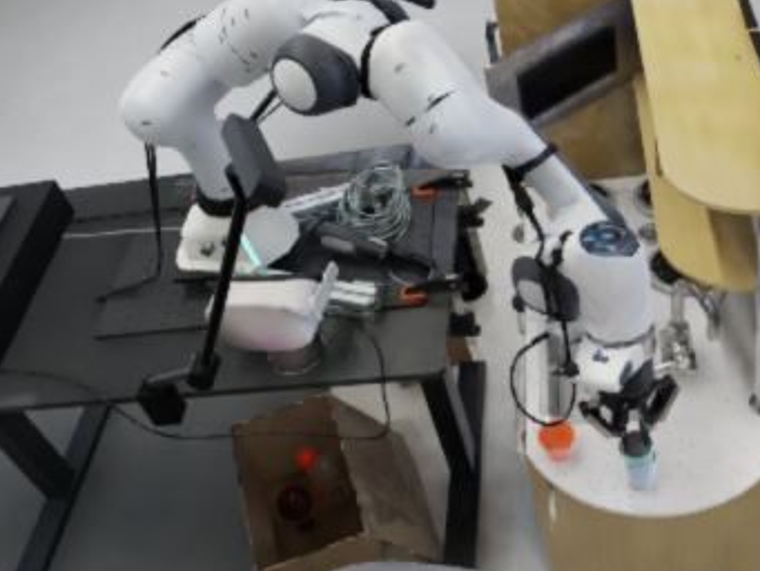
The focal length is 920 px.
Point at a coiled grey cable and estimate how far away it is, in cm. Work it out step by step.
Position in the image: (397, 184)
Edge pixels: (350, 186), (407, 209)
Size in the image = √((407 - 350)² + (209 - 186)²) = 61 px
Actual size ≈ 11.4 cm
Depth = focal length × actual size / size in the image = 920 × 11.4 / 61 = 171.9 cm
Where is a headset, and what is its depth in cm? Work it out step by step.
Position in the image: (299, 308)
Edge pixels: (277, 274), (280, 349)
Size in the image = √((280 - 277)² + (349 - 274)²) = 75 px
Actual size ≈ 11.5 cm
Depth = focal length × actual size / size in the image = 920 × 11.5 / 75 = 141.1 cm
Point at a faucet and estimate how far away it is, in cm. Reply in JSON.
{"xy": [678, 297], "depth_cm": 139.9}
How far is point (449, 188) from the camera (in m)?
1.669
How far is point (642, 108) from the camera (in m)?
1.583
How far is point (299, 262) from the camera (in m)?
1.634
